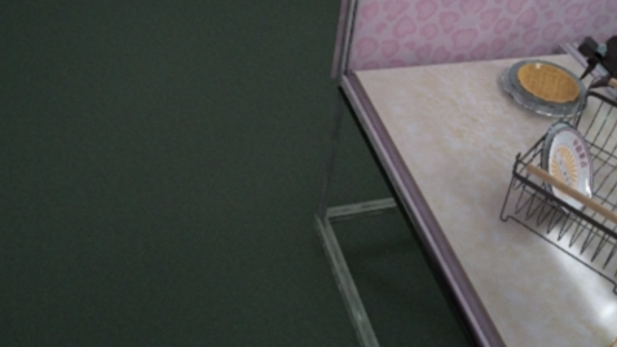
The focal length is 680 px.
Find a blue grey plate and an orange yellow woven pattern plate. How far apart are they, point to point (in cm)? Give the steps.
Blue grey plate: pixel (525, 93), depth ≈ 186.9 cm
Orange yellow woven pattern plate: pixel (559, 92), depth ≈ 190.8 cm
Offset in the image plane ≈ 10.3 cm
Depth offset = 190.8 − 186.9 = 3.9 cm
Straight-line distance = √(offset in the image plane² + depth offset²) = √(10.3² + 3.9²) = 11.0 cm
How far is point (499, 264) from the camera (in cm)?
141.1
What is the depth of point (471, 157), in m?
1.665
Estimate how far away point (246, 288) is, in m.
2.160
